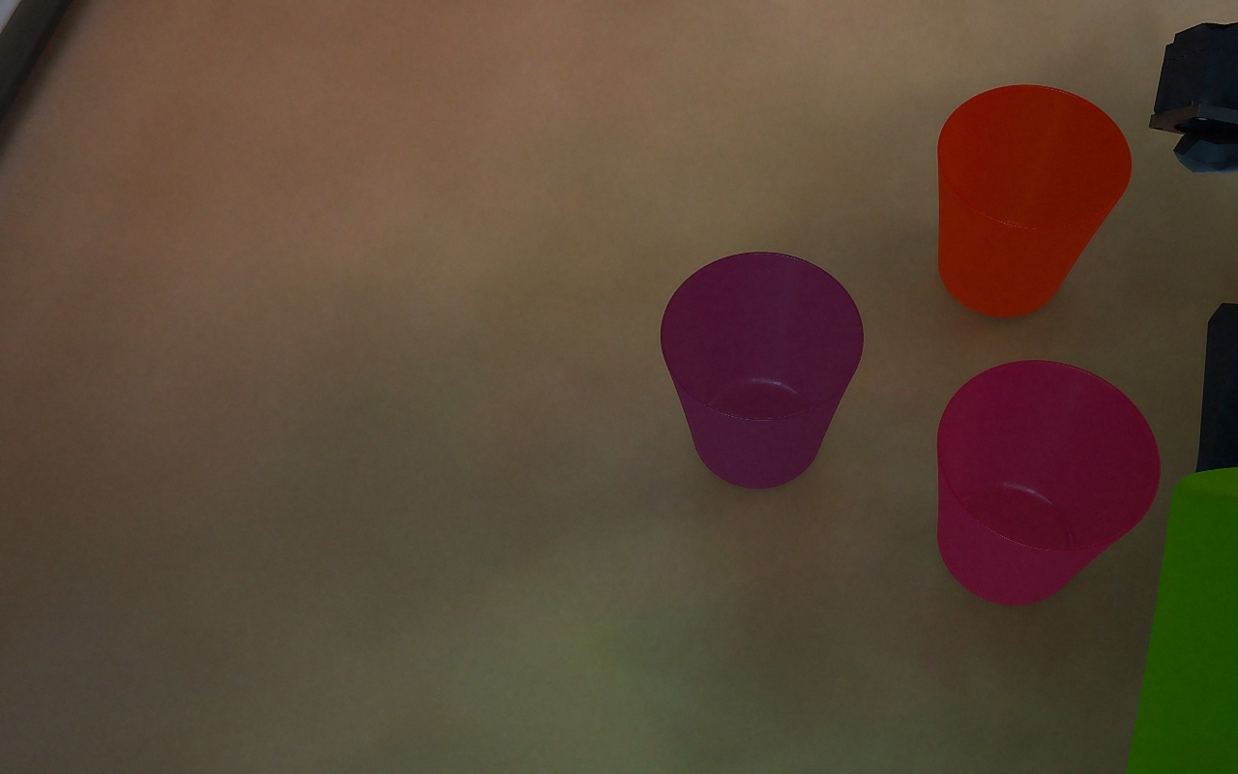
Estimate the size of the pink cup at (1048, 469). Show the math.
Real span ≈ 9.3 cm
Endpoints: (1048, 361), (1048, 596)
Apparent span = 596 − 361 = 235 px
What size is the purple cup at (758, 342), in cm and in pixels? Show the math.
Real span ≈ 9.6 cm
Endpoints: (703, 462), (798, 257)
Apparent span = √((798 − 703)² + (462 − 257)²) = 226 px
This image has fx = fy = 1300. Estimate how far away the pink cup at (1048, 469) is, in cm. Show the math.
Distance from the camera = focal length × real span ÷ apparent span = 1300 × 9.3 ÷ 235 = 51.4 cm
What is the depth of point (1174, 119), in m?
0.323
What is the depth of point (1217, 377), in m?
0.374
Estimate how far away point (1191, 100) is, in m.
0.319
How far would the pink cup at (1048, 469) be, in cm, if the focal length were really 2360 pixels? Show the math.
Distance from the camera = focal length × real span ÷ apparent span = 2360 × 9.3 ÷ 235 = 93.4 cm
